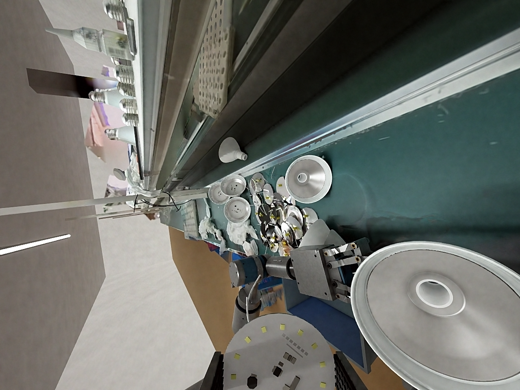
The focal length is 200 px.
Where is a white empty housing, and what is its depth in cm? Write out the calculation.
Position in the image: (311, 173)
Endpoints: (297, 201), (319, 157)
Size in the image = sqrt((319 - 297)**2 + (201 - 157)**2) = 49 px
Actual size ~ 11.9 cm
Depth = focal length * actual size / size in the image = 200 * 11.9 / 49 = 48.6 cm
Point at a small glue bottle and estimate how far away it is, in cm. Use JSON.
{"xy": [111, 44], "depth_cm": 21.2}
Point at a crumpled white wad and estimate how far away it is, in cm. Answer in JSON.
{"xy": [207, 225], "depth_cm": 131.6}
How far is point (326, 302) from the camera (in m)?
1.530
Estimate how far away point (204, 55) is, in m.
1.038
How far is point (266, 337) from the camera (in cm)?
13.5
